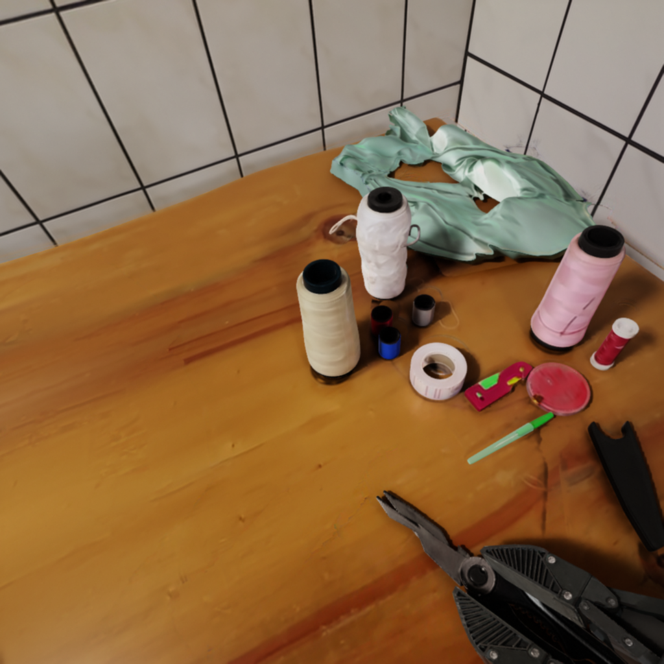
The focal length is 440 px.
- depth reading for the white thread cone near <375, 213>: 0.417 m
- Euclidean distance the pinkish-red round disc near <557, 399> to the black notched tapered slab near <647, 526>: 0.118 m
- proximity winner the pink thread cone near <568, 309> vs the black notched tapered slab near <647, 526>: The black notched tapered slab
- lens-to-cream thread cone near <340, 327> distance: 0.395 m
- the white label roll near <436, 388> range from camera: 0.413 m
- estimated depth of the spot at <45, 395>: 0.476 m
